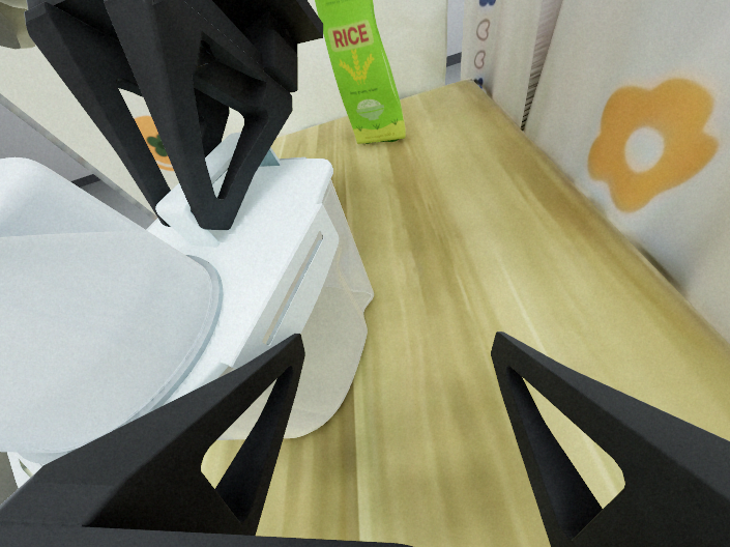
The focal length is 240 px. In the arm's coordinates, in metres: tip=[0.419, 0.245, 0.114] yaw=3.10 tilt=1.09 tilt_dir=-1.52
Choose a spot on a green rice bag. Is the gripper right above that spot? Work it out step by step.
Green rice bag: pixel (361, 61)
Spot straight below the gripper: (418, 388)
Error right in the picture ≈ -0.045 m
Error up in the picture ≈ 0.407 m
Picture right, in the arm's axes = (cos(yaw), sin(yaw)) = (cos(3.10), sin(3.10)) = (-0.999, 0.042)
Picture up, in the arm's axes = (-sin(yaw), cos(yaw)) = (-0.042, -0.999)
Move = error right × picture right + error up × picture up = -0.045 × (-0.999, 0.042) + 0.407 × (-0.042, -0.999) = (0.028, -0.408) m
Goal = tip + move = (0.419, 0.245) + (0.028, -0.408) = (0.447, -0.163) m
Distance to move = √(0.028² + (-0.408)²) = 0.409 m
Lined up (within 0.02 m)? 0.409 ≥ 0.02, so no
